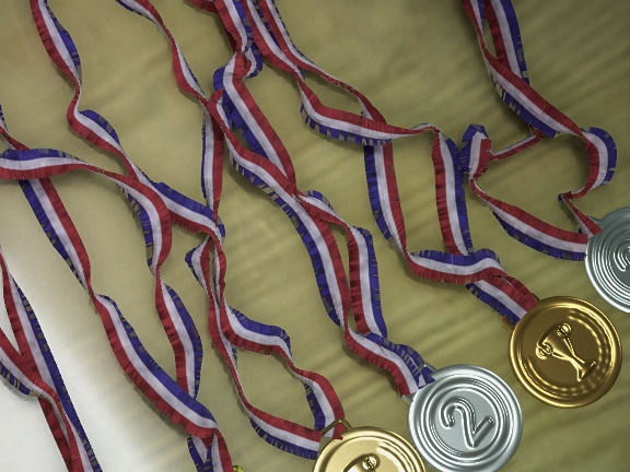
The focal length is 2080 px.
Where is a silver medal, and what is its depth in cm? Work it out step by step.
Location: (458, 401)
Opposite edges: (406, 416), (522, 416)
Size in the image = 522 - 406 = 116 px
Real size ≈ 3.8 cm
Depth = focal length · real size / size in the image = 2080 · 3.8 / 116 = 68.1 cm
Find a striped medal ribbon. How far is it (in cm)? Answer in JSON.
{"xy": [63, 54], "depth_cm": 69.7}
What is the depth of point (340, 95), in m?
0.702
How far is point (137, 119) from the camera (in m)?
0.695
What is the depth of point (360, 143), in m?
0.689
